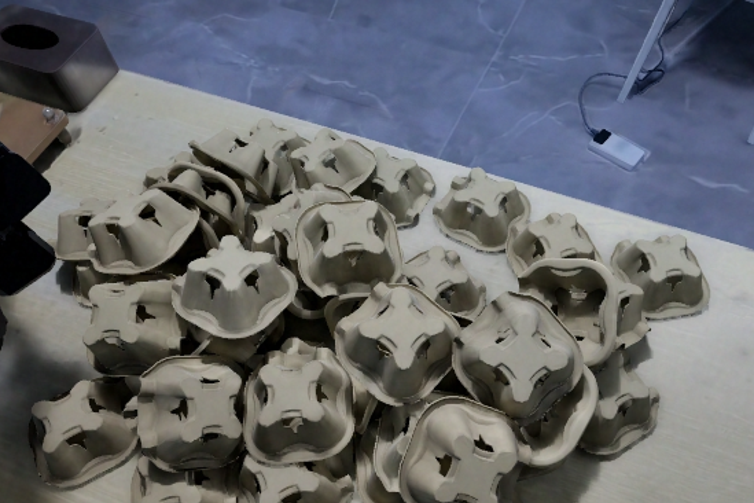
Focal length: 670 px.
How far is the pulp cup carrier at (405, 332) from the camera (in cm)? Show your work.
Actual size ≈ 10.8 cm
Endpoints: (361, 383), (433, 301)
Size in pixels = √((433 − 361)² + (383 − 301)²) = 109 px
Depth = focal length × actual size ÷ size in pixels = 670 × 10.8 ÷ 109 = 66.4 cm
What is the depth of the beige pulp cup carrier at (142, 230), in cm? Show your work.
Actual size ≈ 8.3 cm
Endpoints: (142, 194), (142, 273)
Size in pixels = 273 − 194 = 79 px
Depth = focal length × actual size ÷ size in pixels = 670 × 8.3 ÷ 79 = 70.4 cm
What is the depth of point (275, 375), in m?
0.64
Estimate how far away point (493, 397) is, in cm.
61.9
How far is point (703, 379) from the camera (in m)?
0.73
